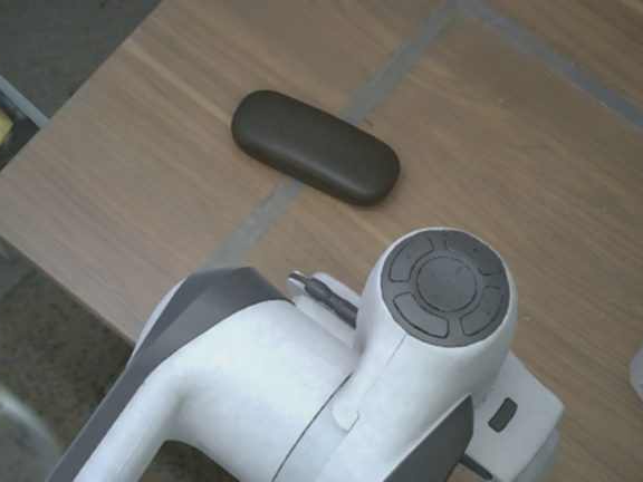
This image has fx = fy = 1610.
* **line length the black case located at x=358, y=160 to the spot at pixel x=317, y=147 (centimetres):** 4
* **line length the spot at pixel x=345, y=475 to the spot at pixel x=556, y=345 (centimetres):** 64
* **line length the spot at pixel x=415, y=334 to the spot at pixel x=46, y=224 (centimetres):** 72
